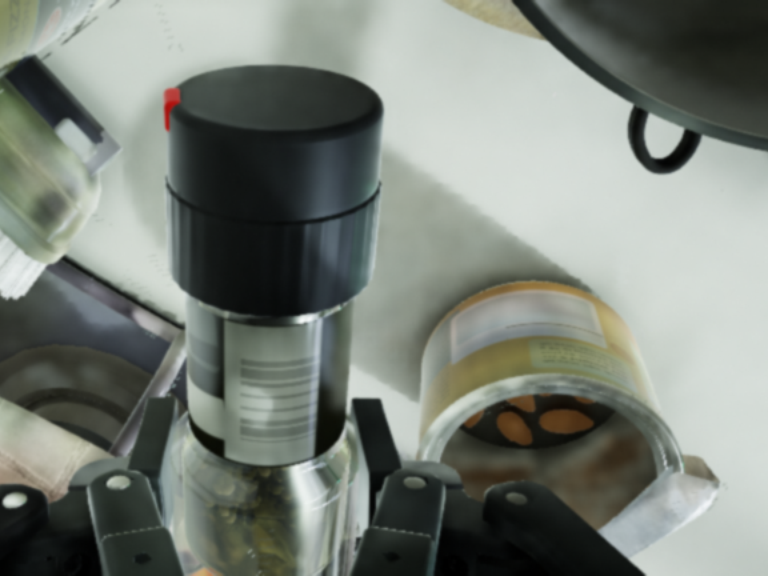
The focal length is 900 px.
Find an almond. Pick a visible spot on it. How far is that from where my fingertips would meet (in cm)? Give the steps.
Where the fingertips would meet: pixel (266, 427), depth ≈ 22.1 cm
Almond: pixel (558, 424), depth ≈ 35.1 cm
Forward = object depth - fingertip depth = 35.1 - 22.1 = 13.0 cm
Right of the fingertips ≈ 11.4 cm
Down from the fingertips ≈ 1.9 cm
Straight-line distance = sqrt(forward^2 + right^2 + down^2) = sqrt(13.0^2 + 11.4^2 + 1.9^2) = 17.4 cm
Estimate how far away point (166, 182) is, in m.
0.169
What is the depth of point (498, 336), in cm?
30.4
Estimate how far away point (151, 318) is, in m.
0.361
